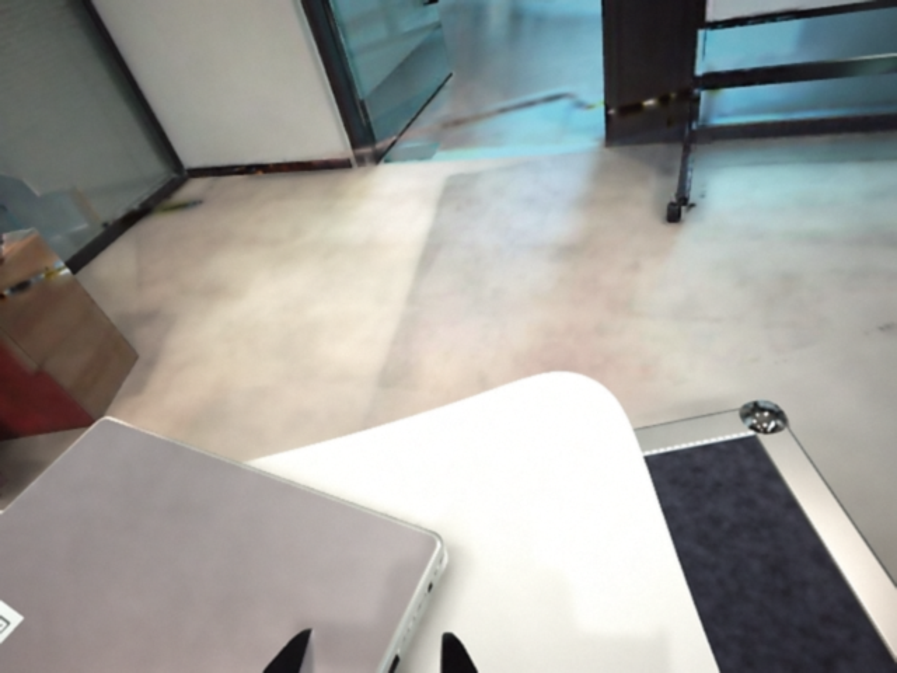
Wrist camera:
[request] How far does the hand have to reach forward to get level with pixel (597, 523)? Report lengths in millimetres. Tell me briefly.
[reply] About 207 millimetres along the axis.
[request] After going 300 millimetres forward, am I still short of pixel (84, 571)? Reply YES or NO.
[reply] NO
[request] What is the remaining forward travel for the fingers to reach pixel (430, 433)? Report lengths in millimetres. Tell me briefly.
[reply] Roughly 292 millimetres ahead of the tips.
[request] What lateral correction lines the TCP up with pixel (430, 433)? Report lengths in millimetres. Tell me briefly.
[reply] That's 4 millimetres to the right.
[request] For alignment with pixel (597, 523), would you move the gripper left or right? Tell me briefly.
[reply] I'd say right.
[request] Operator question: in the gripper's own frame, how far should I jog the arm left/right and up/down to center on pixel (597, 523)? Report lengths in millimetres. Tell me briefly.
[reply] It's 103 millimetres to the right and 120 millimetres down.
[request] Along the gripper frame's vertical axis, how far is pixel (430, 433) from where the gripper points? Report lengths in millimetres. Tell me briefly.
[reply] Move the gripper 104 millimetres down.
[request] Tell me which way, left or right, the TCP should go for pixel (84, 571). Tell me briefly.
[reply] Pixel (84, 571)? left.
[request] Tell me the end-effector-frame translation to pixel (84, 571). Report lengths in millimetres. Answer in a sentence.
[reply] Move 215 millimetres to the left, 164 millimetres down and 225 millimetres forward.
